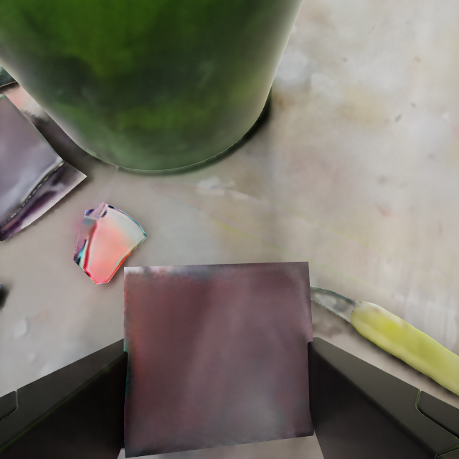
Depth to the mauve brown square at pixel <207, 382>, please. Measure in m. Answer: 0.080 metres
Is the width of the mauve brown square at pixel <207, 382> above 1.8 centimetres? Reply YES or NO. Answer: YES
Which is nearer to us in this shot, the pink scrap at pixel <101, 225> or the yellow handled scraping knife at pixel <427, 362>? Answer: the yellow handled scraping knife
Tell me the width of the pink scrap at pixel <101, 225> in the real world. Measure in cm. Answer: 3.1 centimetres
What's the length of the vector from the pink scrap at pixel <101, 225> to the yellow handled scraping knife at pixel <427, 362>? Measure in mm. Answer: 144 millimetres
